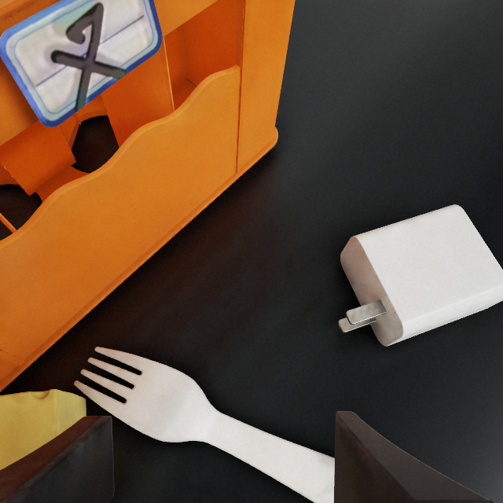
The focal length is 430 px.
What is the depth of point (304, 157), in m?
0.23
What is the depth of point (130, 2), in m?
0.09
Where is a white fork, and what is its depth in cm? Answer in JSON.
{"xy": [165, 394], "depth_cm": 15.9}
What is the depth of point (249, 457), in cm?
15.8
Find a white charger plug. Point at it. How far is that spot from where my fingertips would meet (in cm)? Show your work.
Where the fingertips would meet: pixel (217, 451), depth ~ 10.9 cm
White charger plug: pixel (424, 288), depth ~ 16.5 cm
Ahead = object depth - fingertip depth = 16.5 - 10.9 = 5.6 cm
Right of the fingertips ~ 7.6 cm
Down from the fingertips ~ -3.7 cm
Straight-line distance = sqrt(ahead**2 + right**2 + down**2) = sqrt(5.6**2 + 7.6**2 + (-3.7)**2) = 10.1 cm
